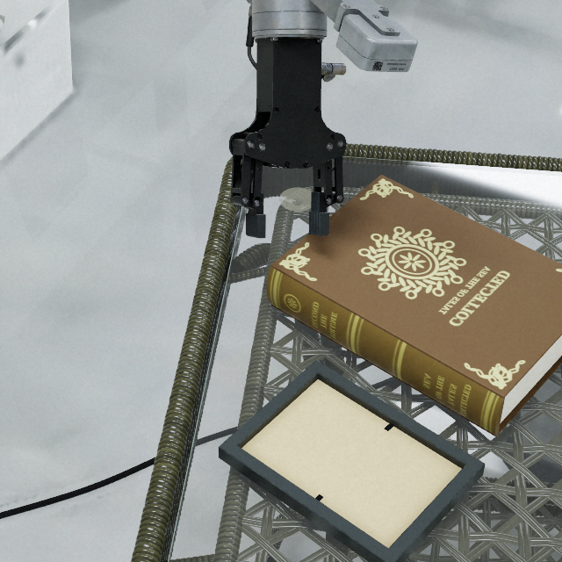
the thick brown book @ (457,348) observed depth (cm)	93.3
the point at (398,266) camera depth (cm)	99.7
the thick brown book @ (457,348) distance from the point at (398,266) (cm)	9.6
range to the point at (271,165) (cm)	96.6
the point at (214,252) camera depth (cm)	107.7
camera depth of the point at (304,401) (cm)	94.4
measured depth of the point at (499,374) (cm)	91.4
